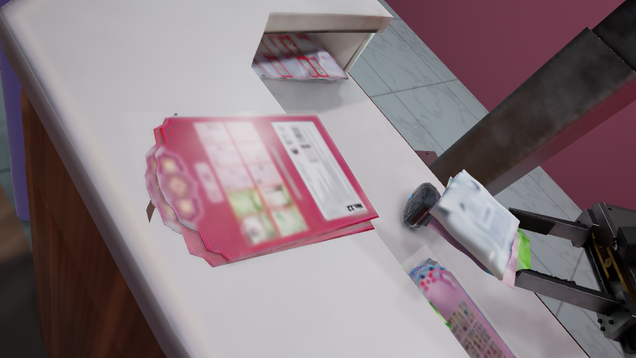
camera depth of the red card packet near 212,183	11.4 in.
range the red card packet near 212,183 to point 536,96	32.8 in.
point 604,20 camera range	29.8 in.
closer: the silvery-white packet near 467,202 or point 536,96	The silvery-white packet near 467,202.
z offset point 510,267 from point 176,176	2.6 in.
point 266,71 camera distance	26.4 in.
